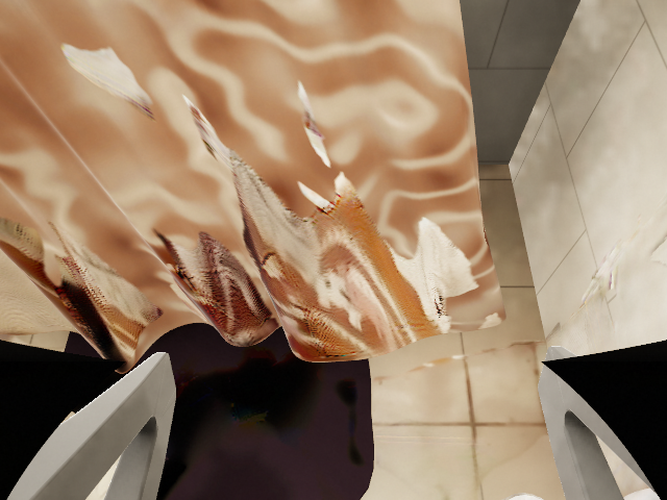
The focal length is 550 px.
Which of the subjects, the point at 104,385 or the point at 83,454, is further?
the point at 104,385

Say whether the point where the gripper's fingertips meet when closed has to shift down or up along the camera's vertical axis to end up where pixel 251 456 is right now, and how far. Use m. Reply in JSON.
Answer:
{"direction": "down", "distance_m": 0.371}

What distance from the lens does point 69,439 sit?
0.090 meters

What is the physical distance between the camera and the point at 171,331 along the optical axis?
118.4 centimetres

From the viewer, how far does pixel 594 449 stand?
0.115 m

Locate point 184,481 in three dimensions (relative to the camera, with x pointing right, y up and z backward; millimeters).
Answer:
(-281, -438, -1033)

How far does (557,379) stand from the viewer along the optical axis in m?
0.122

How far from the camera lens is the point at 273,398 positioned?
1113mm

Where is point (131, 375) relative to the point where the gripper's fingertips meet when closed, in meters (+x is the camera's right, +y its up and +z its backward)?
(-0.048, 0.002, 0.017)

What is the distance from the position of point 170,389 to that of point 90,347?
115.4cm

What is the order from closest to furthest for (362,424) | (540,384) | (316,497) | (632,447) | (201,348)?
(632,447) → (540,384) → (316,497) → (362,424) → (201,348)

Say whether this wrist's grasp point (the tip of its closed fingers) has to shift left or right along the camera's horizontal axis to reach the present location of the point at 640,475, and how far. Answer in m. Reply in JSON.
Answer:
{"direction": "right", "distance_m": 0.046}

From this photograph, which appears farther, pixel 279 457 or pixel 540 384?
pixel 279 457

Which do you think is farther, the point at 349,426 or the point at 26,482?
the point at 349,426

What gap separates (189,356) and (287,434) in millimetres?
267

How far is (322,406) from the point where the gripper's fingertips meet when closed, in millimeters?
1015

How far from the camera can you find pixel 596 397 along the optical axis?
16 millimetres

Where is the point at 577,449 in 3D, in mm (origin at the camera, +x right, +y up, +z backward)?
(52, -42, -115)

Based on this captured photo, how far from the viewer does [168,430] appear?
12.9cm

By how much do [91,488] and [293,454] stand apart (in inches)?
40.60

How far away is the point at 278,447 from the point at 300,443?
0.141ft

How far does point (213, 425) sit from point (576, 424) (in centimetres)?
105.7

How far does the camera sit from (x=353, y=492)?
102.5cm

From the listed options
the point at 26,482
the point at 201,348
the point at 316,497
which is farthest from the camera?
the point at 201,348

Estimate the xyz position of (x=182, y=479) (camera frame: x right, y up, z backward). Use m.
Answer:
(-0.285, -0.435, -1.035)

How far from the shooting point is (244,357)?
1.155m

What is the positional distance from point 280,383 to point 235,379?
96mm
